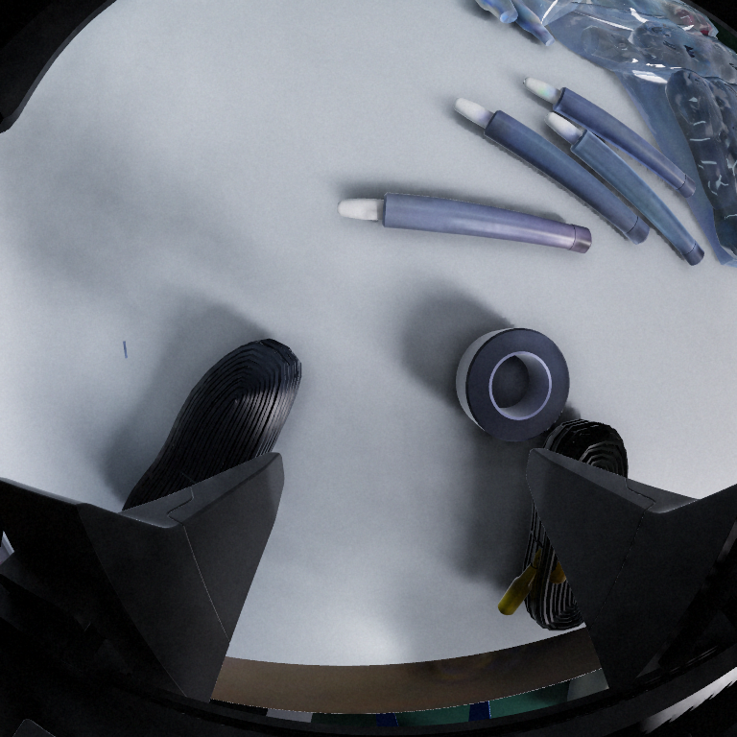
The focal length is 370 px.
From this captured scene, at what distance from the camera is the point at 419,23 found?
0.155m

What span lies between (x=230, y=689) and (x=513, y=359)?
32.0cm

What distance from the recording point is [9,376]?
18.3 cm

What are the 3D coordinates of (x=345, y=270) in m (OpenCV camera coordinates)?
(-0.011, -0.046, 0.167)

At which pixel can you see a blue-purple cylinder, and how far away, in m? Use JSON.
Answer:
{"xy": [392, 210], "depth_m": 0.149}

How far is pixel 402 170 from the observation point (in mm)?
163

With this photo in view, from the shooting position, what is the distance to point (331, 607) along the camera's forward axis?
0.180 m

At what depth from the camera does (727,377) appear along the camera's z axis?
6.26 inches

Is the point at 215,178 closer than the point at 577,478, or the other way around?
the point at 577,478

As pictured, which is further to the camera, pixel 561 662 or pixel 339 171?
pixel 561 662

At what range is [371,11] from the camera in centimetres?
15.5

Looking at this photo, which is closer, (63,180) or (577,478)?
(577,478)

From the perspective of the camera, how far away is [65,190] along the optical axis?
0.172m

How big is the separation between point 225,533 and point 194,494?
0.011 metres

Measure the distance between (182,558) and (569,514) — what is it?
0.284 feet

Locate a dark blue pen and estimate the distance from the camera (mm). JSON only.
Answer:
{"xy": [592, 191], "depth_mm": 145}

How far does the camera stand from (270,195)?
167 millimetres

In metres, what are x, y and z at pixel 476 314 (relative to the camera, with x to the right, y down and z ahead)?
(0.051, -0.026, 0.166)

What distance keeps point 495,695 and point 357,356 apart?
0.905 feet
